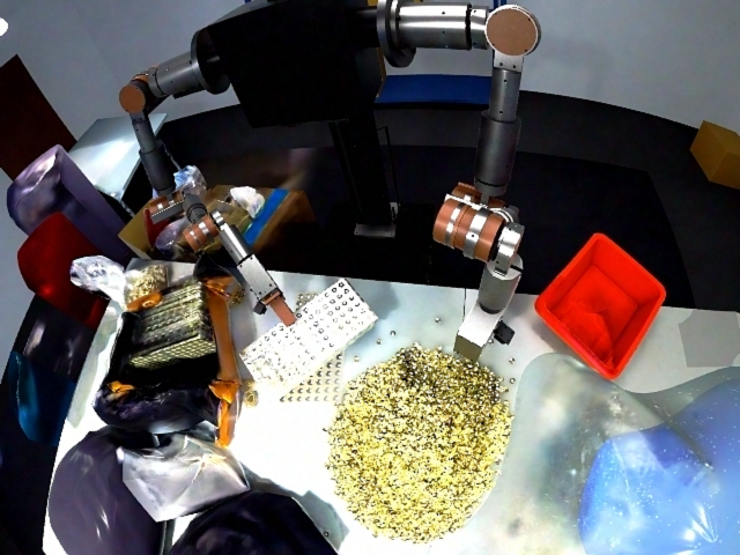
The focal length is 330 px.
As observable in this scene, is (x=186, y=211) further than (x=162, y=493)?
Yes

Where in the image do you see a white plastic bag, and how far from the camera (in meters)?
(169, 486), 0.517 meters

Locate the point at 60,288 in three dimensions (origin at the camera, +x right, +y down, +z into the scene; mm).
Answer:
(-1835, 65, 1371)

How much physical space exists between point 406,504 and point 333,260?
0.970m

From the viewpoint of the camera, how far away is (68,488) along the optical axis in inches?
17.39

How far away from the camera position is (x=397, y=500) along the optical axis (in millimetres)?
533

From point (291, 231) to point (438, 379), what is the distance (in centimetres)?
94.2

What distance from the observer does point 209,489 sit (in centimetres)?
53.1

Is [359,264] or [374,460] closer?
[374,460]

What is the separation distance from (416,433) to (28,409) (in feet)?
6.289

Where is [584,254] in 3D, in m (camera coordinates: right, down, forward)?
(0.493, -0.052, 0.655)

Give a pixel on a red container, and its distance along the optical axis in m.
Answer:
(614, 289), 0.676 m

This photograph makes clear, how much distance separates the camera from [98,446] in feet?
1.686

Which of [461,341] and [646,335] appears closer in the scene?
[461,341]

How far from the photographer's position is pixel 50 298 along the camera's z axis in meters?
1.303

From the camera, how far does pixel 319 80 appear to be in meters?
0.569

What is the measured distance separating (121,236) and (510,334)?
1805 millimetres

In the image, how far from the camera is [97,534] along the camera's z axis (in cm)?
38.7

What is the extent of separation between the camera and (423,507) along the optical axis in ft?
1.688
